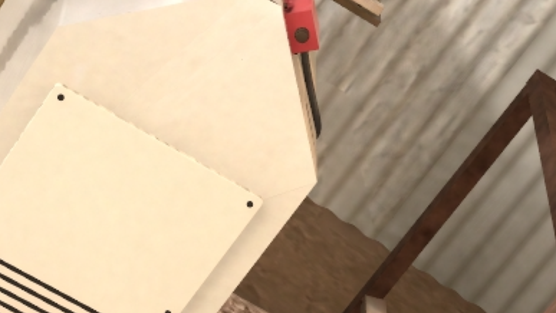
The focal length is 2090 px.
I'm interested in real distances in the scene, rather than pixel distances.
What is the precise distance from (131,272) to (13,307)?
234 millimetres

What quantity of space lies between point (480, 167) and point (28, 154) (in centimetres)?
146.9

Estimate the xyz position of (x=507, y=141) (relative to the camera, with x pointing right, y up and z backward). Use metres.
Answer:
(0.528, 0.035, -4.809)

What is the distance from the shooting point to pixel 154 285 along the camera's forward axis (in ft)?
12.537

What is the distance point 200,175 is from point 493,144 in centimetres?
127.6

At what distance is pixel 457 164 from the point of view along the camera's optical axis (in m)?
5.478

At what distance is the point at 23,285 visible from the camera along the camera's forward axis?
3.826 metres

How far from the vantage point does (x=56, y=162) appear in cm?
369.9

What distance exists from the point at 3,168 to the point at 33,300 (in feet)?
0.924

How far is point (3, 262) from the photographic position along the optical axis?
3802 millimetres

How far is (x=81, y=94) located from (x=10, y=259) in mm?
364

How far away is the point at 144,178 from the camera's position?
12.179 feet

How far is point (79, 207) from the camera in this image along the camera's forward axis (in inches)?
147.37

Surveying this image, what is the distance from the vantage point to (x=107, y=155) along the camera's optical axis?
12.108 ft

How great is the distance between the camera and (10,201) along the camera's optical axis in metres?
3.740

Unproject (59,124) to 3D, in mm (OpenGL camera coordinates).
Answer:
(-382, 57, -3661)

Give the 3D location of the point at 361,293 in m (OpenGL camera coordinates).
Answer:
(0.201, -0.331, -5.047)
